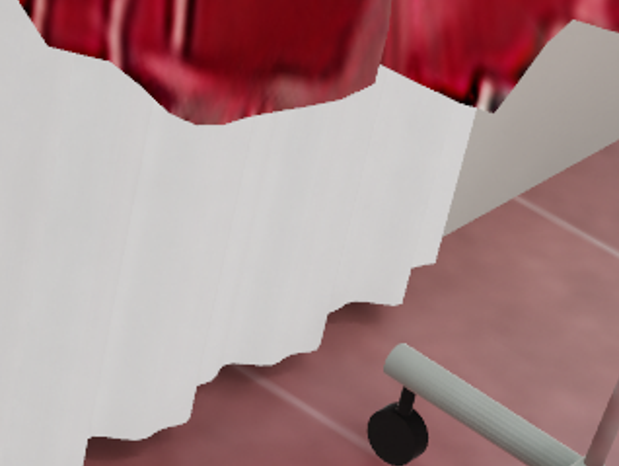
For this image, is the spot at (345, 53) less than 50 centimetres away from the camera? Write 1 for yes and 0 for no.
0
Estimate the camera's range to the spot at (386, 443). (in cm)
223.7 centimetres
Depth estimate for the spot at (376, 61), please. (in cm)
81.3 centimetres
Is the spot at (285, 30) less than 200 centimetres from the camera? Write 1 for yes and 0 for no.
1
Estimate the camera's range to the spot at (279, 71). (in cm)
83.1 centimetres
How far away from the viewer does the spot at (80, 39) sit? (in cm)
83.9 centimetres
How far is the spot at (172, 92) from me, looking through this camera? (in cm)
86.6 centimetres
